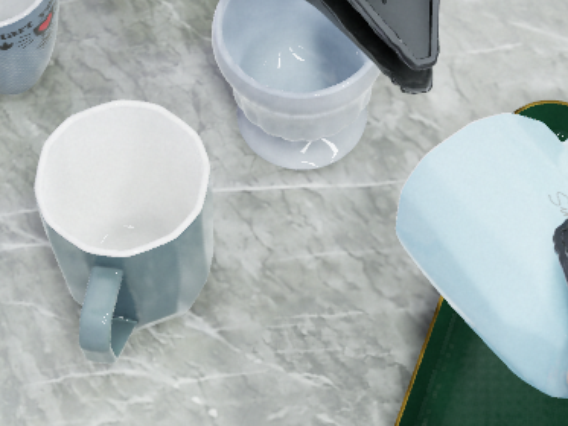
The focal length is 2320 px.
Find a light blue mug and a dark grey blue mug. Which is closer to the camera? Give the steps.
Light blue mug: pixel (457, 232), depth ≈ 97.4 cm
Dark grey blue mug: pixel (107, 168), depth ≈ 116.0 cm
Comparison: 97.4 < 116.0
Answer: light blue mug
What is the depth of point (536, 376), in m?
0.96
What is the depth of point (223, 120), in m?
1.24
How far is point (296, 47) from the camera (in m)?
1.24
